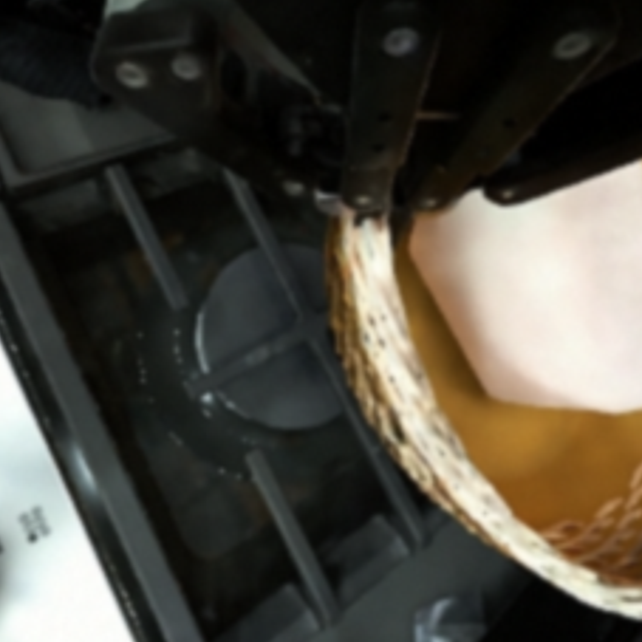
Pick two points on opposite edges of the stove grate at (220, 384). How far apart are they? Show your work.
Real span ≈ 24.5 cm
Edges: (120, 164), (331, 627)
Apparent span = √((331 - 120)² + (627 - 164)²) = 509 px
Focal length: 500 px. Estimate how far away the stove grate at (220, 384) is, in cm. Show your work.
Distance from the camera = focal length × real span / apparent span = 500 × 24.5 / 509 = 24.1 cm
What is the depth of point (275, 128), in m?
0.130
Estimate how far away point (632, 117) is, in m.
0.100
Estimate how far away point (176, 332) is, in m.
0.296
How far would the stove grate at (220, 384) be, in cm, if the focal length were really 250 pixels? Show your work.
Distance from the camera = focal length × real span / apparent span = 250 × 24.5 / 509 = 12.0 cm
